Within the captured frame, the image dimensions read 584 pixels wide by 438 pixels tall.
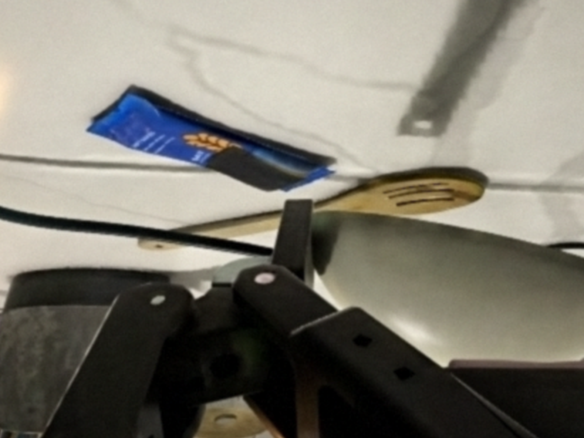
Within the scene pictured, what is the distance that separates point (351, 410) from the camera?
99 millimetres

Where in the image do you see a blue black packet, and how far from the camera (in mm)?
[223, 148], 332 mm

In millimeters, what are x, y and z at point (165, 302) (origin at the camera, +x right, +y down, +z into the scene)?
(-22, 14, 109)

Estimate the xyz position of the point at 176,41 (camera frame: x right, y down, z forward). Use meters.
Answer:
(-0.048, -0.074, 0.250)

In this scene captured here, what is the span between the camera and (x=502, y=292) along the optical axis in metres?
0.127

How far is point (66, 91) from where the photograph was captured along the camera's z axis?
29.4cm

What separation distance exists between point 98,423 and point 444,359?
0.083 metres

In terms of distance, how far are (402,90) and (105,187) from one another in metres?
0.229

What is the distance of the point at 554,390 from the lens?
0.289ft

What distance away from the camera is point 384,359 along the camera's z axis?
0.085 metres

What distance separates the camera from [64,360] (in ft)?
2.005

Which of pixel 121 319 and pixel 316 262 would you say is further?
pixel 316 262

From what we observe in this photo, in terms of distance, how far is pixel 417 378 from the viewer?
81mm

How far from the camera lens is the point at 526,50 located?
0.244 m

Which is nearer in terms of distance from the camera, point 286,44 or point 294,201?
point 294,201

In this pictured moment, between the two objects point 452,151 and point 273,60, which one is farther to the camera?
point 452,151

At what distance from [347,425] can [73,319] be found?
1.888 feet
